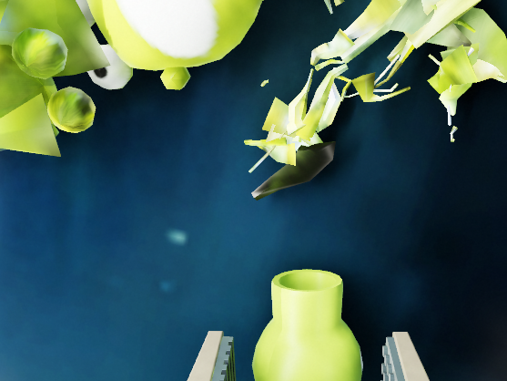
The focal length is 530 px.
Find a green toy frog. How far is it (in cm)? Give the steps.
Pixel: (323, 353)
Endpoints: (253, 370), (362, 368)
Apparent size = √((362 - 253)² + (370 - 368)²) = 109 px
Physical size ≈ 3.1 cm
Distance from the camera = focal length × physical size / apparent size = 530 × 3.1 / 109 = 15.1 cm
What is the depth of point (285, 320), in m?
0.146
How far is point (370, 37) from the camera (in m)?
0.129
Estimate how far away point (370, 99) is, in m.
0.135
